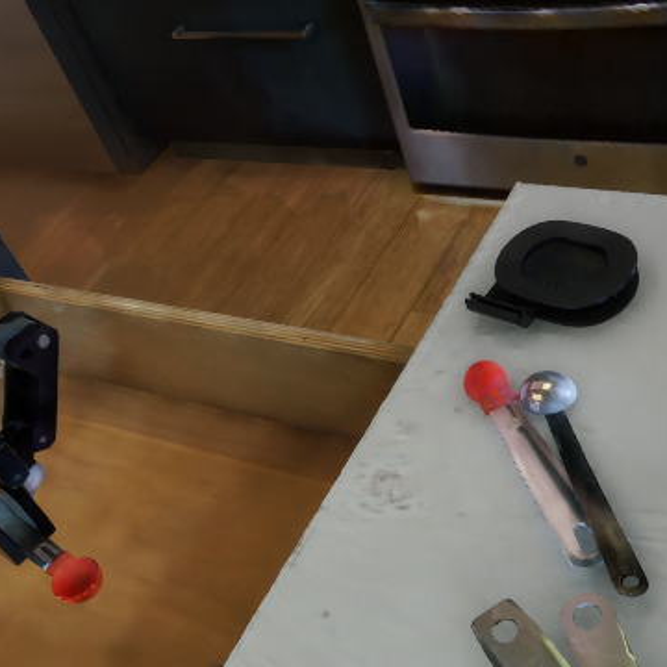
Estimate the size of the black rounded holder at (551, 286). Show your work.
True span ≈ 6.3 cm
Edge pixels: (494, 274), (638, 274)
Apparent span = 638 - 494 = 144 px
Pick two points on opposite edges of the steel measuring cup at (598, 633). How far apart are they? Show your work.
True span ≈ 1.7 cm
Edge pixels: (569, 646), (620, 625)
Apparent span = √((620 - 569)² + (646 - 625)²) = 55 px
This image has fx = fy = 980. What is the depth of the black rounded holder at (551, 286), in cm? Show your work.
Depth = focal length · true span / apparent span = 980 · 6.3 / 144 = 42.9 cm
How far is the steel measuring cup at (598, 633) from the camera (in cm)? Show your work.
Depth = focal length · true span / apparent span = 980 · 1.7 / 55 = 30.3 cm
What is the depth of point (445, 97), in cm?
182.3
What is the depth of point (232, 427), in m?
0.651
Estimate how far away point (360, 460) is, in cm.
39.9
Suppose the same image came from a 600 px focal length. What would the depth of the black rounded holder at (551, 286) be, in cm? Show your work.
Depth = focal length · true span / apparent span = 600 · 6.3 / 144 = 26.2 cm
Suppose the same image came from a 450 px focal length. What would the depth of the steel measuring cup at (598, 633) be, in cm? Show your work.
Depth = focal length · true span / apparent span = 450 · 1.7 / 55 = 13.9 cm
